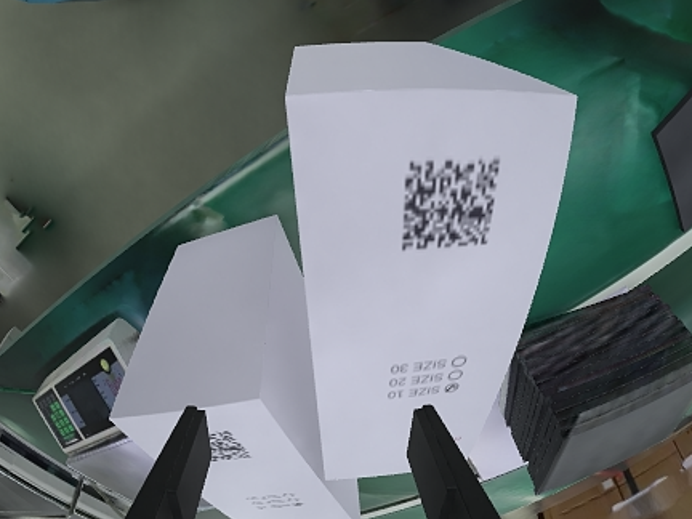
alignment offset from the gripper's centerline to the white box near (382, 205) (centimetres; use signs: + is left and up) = [-2.7, 7.7]
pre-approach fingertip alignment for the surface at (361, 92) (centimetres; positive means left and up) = [-1.7, 11.7]
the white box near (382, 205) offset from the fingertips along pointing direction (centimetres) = 3.4
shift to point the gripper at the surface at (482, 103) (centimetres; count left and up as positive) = [-6.1, 11.6]
